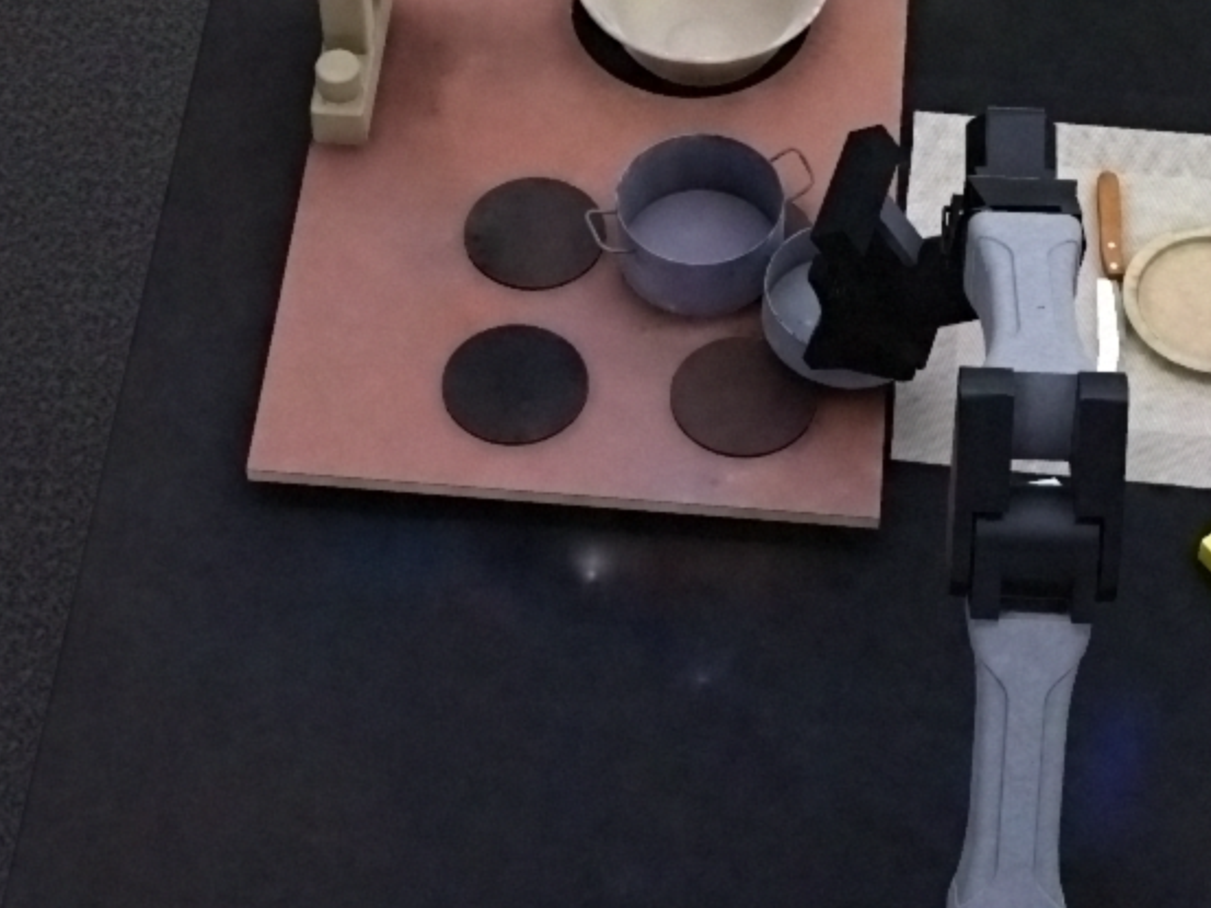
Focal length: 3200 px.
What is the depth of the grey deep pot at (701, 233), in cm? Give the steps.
Real span ≈ 12.8 cm
Edges: (651, 304), (728, 136)
Span in the image = √((728 − 651)² + (304 − 136)²) = 185 px
Depth = focal length × real span / span in the image = 3200 × 12.8 / 185 = 221.4 cm
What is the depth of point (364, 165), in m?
2.243
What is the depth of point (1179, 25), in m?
2.390
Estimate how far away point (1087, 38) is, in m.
2.381
